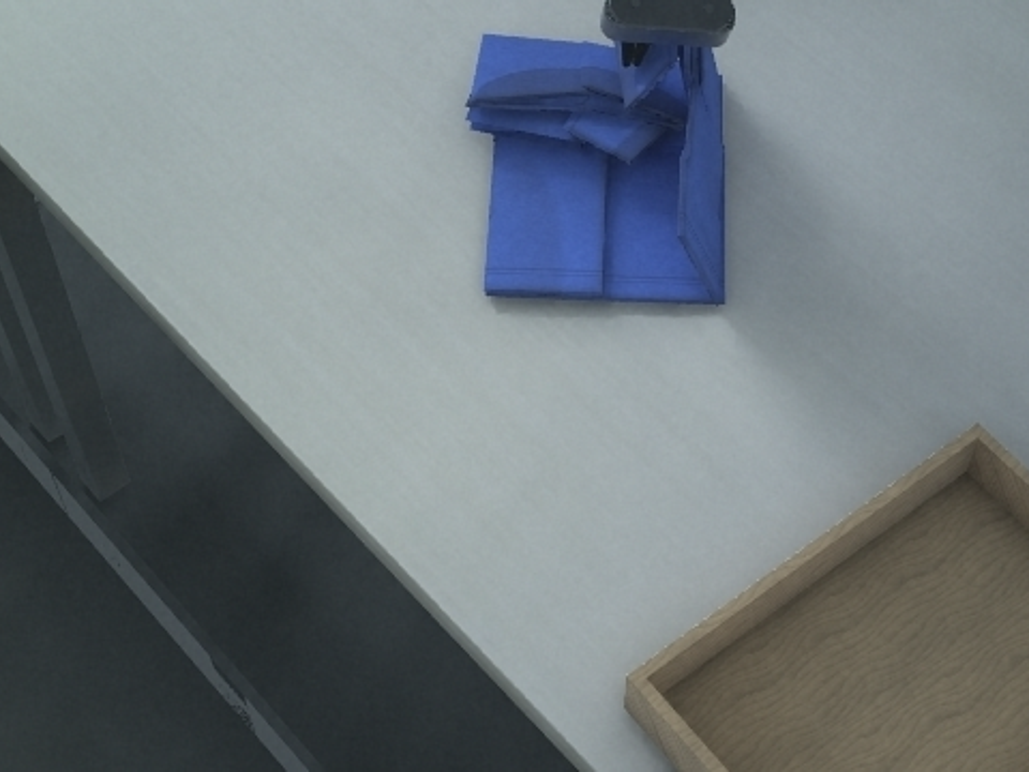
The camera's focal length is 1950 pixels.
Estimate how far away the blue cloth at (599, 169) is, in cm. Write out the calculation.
Actual size ~ 16.0 cm
Opposite edges: (493, 165), (724, 175)
Size in pixels = sqrt((724 - 493)**2 + (175 - 165)**2) = 231 px
Depth = focal length * actual size / size in pixels = 1950 * 16.0 / 231 = 135.1 cm
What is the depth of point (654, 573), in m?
1.186
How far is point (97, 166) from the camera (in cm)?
136.9
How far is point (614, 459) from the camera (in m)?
1.232
